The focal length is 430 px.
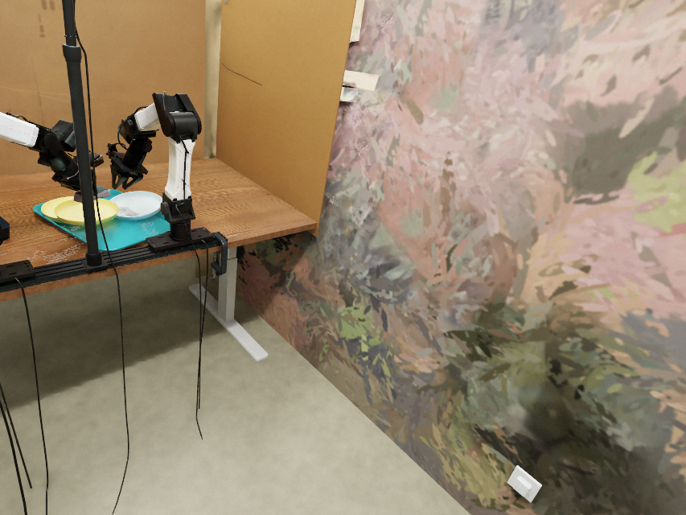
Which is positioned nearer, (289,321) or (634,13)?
(634,13)

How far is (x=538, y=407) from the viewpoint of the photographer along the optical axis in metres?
1.27

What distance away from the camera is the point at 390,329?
5.408 feet

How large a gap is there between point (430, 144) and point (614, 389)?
0.84 meters

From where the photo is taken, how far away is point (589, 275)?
3.557 ft

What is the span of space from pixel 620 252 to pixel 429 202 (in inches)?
21.88

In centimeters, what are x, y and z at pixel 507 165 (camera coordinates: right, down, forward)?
(44.7, -25.0, 117.3)

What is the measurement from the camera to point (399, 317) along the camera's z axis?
5.249ft

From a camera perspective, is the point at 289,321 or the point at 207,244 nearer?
the point at 207,244

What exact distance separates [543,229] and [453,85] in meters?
0.48

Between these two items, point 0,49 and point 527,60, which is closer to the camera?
point 527,60

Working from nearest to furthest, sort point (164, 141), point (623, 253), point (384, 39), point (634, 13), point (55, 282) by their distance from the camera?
point (634, 13)
point (623, 253)
point (55, 282)
point (384, 39)
point (164, 141)

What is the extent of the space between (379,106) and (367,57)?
0.16 meters

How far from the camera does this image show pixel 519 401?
1.31 meters

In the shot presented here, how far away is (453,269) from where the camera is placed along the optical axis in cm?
137.8

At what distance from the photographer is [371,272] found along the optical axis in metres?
1.65

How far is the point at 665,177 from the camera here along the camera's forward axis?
925 mm

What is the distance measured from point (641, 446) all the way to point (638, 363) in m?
0.23

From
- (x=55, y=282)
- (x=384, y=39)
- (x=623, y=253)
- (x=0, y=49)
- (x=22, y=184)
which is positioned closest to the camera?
(x=623, y=253)

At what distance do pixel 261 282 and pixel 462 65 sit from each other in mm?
1453

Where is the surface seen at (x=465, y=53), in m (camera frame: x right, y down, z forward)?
(0.336, -0.560, 1.186)

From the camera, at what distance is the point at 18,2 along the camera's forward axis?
1476 millimetres

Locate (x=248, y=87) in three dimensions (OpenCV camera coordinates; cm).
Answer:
(-41.3, -74.2, 190.5)
